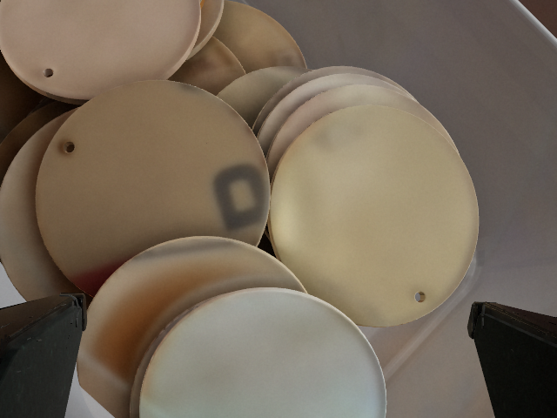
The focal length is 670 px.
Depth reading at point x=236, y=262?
5.1 inches.
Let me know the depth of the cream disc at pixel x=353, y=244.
5.6 inches.
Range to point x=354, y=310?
5.5 inches.
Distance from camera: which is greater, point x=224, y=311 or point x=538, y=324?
Point x=224, y=311.
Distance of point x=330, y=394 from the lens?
5.2 inches.
